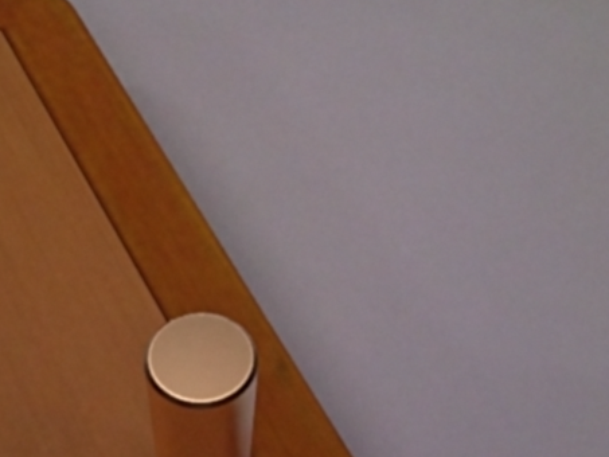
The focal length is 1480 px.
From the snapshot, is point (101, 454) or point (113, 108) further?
point (113, 108)

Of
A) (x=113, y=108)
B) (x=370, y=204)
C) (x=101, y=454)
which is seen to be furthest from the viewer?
(x=370, y=204)

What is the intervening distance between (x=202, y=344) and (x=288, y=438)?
47 mm

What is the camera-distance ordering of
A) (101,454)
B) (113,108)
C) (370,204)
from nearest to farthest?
(101,454), (113,108), (370,204)

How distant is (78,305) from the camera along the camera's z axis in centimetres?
14.6

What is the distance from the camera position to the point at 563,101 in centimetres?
19.6

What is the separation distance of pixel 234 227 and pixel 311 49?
0.032m

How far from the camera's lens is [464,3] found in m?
0.207

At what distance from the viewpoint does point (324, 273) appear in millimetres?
177

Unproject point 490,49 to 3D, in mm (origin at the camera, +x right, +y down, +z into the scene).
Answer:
(25, -24, 201)

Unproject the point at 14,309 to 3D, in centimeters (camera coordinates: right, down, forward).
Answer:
(-2.9, 0.8, 14.6)

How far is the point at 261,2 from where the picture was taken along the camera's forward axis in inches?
8.08

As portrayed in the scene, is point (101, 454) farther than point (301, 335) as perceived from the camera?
No

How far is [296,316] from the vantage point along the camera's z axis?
0.568 ft

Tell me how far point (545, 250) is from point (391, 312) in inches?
0.83

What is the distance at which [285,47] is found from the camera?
0.656 feet

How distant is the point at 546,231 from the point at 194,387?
9.8 cm

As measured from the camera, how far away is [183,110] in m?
0.192

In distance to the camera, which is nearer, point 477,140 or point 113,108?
point 113,108

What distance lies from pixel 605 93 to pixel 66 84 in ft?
0.241

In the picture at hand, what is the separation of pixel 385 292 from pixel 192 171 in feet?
0.097

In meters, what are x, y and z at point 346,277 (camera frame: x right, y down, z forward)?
(0.005, 0.006, 0.177)

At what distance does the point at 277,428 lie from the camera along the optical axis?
5.47 inches
